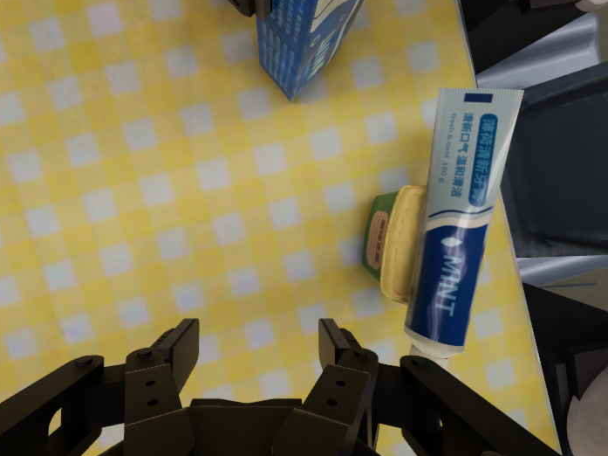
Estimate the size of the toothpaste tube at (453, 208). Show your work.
True size ≈ 17.9 cm
Opposite edges: (421, 351), (481, 88)
Size in pixels = sqrt((481 - 421)^2 + (351 - 88)^2) = 270 px
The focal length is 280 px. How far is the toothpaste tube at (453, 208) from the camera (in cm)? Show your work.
Depth = focal length * true size / size in pixels = 280 * 17.9 / 270 = 18.6 cm
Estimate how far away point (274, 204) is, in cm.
26.7
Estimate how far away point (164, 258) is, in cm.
26.6
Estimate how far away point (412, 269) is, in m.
0.21
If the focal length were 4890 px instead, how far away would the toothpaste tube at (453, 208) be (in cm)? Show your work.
Depth = focal length * true size / size in pixels = 4890 * 17.9 / 270 = 324.2 cm
